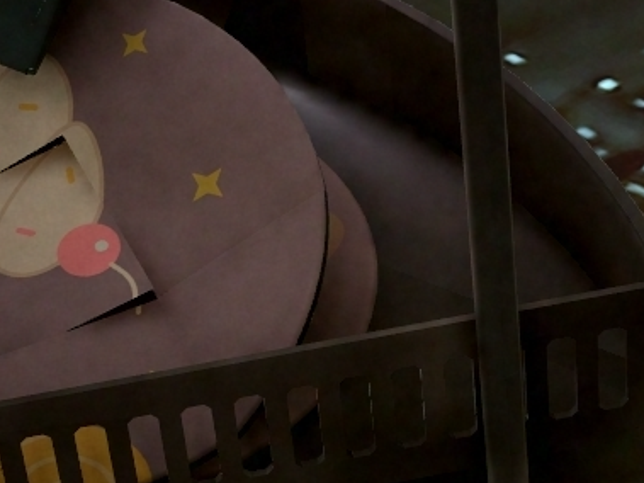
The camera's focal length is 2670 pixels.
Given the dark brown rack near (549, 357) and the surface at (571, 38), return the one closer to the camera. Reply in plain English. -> For the dark brown rack near (549, 357) versus the surface at (571, 38), closer to the camera is the dark brown rack near (549, 357).
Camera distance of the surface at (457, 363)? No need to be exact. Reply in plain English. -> Judging by eye, the surface at (457, 363) is 64 cm from the camera.
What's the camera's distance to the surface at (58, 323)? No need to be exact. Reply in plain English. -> The distance between the lens and the surface at (58, 323) is 65 cm.
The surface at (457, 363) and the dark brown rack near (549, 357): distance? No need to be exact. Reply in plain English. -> The dark brown rack near (549, 357) lies at a distance from the surface at (457, 363) of about 2 cm.
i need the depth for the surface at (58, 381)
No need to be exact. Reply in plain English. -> The range from the camera to the surface at (58, 381) is 63 cm.
